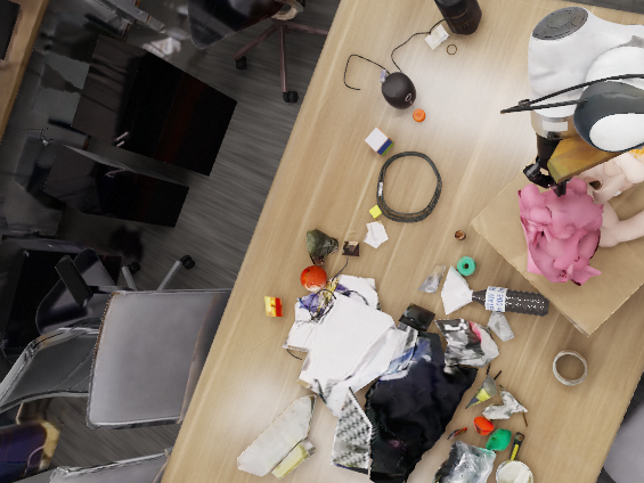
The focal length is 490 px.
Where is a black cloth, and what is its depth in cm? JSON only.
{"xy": [410, 412], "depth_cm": 132.4}
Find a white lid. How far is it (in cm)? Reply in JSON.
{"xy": [522, 475], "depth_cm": 125.5}
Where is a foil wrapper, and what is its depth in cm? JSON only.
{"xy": [475, 340], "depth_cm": 132.3}
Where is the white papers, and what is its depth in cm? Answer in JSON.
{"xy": [364, 352], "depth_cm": 140.6}
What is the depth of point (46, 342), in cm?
169.8
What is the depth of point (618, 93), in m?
0.584
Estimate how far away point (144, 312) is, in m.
1.555
